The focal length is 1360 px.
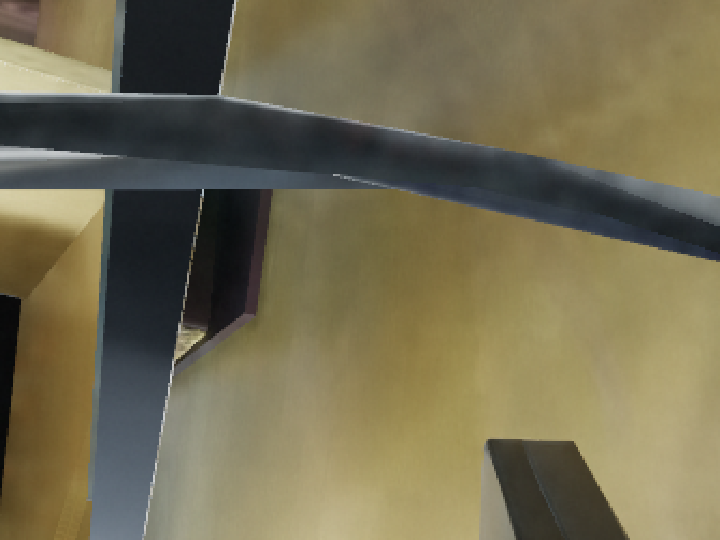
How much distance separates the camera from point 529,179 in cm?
5.3

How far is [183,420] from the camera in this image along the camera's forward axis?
0.341m

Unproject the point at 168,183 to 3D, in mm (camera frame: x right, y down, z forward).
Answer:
(-7, -3, 53)

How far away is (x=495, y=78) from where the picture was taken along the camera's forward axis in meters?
0.250

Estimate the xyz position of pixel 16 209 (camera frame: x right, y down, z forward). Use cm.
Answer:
(-11.4, -2.0, 44.4)

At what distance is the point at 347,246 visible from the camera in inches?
11.22

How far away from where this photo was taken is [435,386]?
9.58 inches

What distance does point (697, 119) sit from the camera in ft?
0.655

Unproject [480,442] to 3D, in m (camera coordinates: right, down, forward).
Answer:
(0.020, 0.028, 0.228)

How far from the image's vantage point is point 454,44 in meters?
0.265

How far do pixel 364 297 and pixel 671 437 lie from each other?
0.312 feet

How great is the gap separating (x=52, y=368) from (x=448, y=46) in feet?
0.759

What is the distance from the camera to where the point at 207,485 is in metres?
0.319

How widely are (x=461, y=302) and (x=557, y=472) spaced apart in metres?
0.090

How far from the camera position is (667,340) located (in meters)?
0.194
